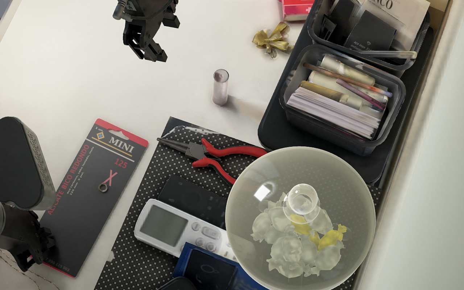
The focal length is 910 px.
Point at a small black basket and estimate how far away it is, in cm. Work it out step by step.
Position in the image: (340, 138)
Edges: (287, 75), (393, 122)
Apparent size = sqrt((393 - 287)^2 + (122 - 75)^2) = 116 px
Real size: about 12.8 cm
Distance from the camera = focal length * real size / apparent size = 910 * 12.8 / 116 = 100.4 cm
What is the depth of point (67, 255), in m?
1.09
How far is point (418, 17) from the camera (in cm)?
100.9
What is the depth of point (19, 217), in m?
1.02
